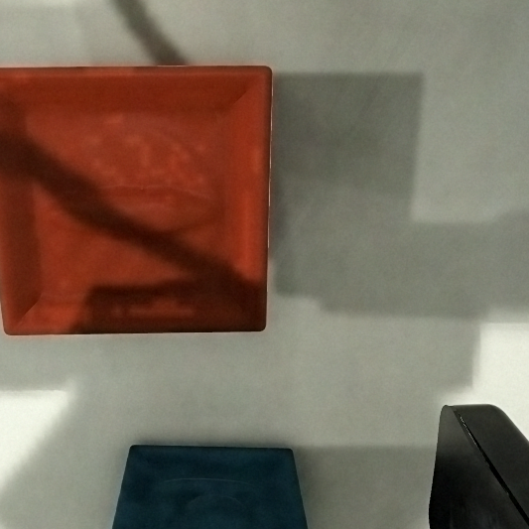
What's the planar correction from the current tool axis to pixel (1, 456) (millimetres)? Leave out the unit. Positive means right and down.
(-61, 74)
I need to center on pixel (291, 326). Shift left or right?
right
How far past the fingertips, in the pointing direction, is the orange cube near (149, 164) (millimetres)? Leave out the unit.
28
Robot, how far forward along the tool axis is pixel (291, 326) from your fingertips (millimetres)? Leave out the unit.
81
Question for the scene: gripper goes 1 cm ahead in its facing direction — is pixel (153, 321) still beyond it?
yep
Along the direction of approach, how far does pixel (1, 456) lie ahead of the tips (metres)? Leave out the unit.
0.080
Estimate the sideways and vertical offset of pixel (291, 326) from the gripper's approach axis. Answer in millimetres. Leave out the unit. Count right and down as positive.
(35, 27)
